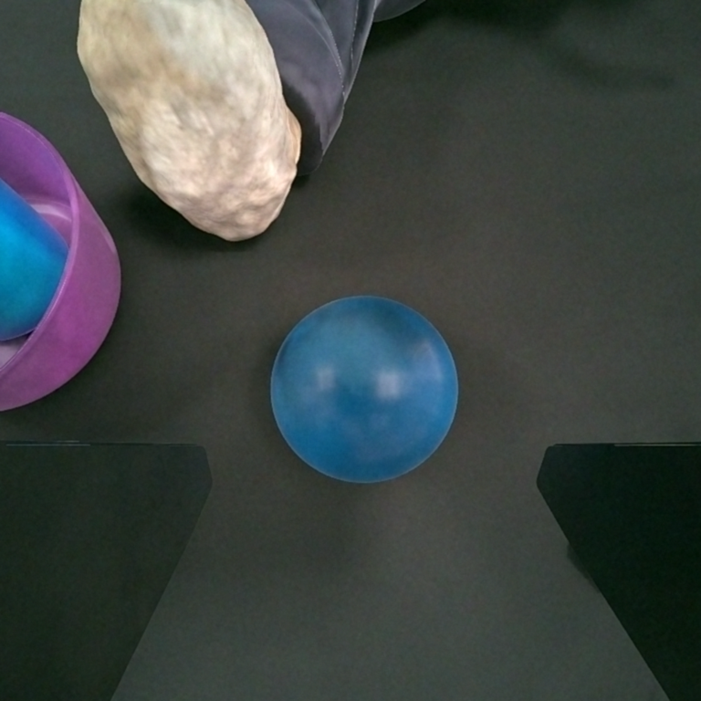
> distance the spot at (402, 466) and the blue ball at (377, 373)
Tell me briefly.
It comes to 0.031 meters.
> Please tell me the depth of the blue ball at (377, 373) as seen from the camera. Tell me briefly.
Its depth is about 0.097 meters.
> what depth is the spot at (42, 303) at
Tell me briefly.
Its depth is about 0.146 meters.
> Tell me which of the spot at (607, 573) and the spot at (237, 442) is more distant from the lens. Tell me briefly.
The spot at (237, 442) is further away.
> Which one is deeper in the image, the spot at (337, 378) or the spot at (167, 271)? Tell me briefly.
The spot at (167, 271) is the more distant one.
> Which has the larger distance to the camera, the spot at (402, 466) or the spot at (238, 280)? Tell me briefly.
The spot at (238, 280) is more distant.
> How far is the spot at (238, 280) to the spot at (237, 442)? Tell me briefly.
Straight line: 0.072 meters.
